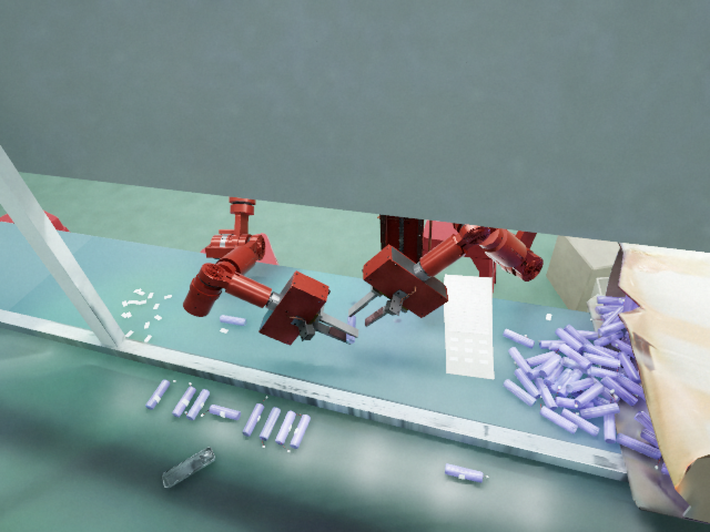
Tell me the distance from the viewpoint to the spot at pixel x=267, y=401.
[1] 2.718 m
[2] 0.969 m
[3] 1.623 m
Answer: 2
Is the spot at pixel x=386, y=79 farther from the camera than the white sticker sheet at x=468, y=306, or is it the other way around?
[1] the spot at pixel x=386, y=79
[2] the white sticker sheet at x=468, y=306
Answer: 2
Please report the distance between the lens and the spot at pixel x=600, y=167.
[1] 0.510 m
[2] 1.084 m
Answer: 1
